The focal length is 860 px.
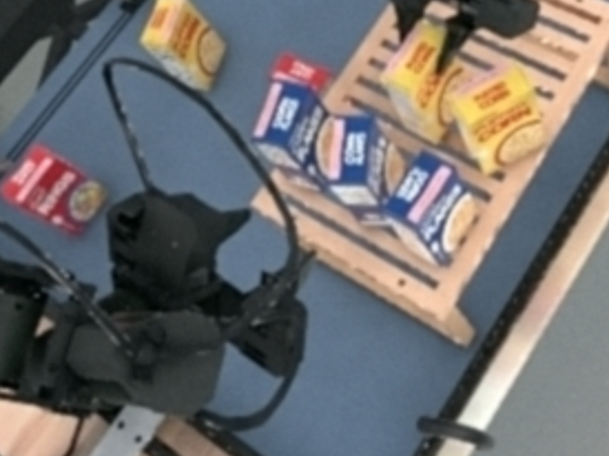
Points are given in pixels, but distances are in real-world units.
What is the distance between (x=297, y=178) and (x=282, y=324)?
34.1cm

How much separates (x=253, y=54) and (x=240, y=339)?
68.9cm

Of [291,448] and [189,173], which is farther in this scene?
[189,173]

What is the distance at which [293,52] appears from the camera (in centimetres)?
122.2

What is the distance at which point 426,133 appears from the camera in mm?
898

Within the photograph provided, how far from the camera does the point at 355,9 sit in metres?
1.211

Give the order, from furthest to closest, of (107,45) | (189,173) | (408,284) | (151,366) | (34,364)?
(107,45) → (189,173) → (408,284) → (34,364) → (151,366)

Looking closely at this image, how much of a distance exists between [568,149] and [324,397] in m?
0.426

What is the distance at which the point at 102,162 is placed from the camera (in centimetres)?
126.6

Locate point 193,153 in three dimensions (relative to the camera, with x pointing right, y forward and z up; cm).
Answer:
(-15.1, 122.1, 10.4)

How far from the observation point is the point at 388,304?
105.8cm

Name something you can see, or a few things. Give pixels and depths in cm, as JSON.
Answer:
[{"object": "yellow cereal box", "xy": [417, 114], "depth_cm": 85.1}, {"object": "blue cereal box", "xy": [435, 198], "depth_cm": 76.6}, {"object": "red cereal box", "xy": [52, 178], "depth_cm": 115.2}, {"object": "wooden slatted shelf", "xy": [590, 12], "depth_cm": 90.5}]

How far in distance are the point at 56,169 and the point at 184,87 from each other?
0.684 metres

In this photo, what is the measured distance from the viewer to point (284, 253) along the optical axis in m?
1.127

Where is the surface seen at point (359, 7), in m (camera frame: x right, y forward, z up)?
(0.078, 1.210, 0.316)

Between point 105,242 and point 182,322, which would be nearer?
point 182,322

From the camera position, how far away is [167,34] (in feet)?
3.742

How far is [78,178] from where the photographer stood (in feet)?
3.892
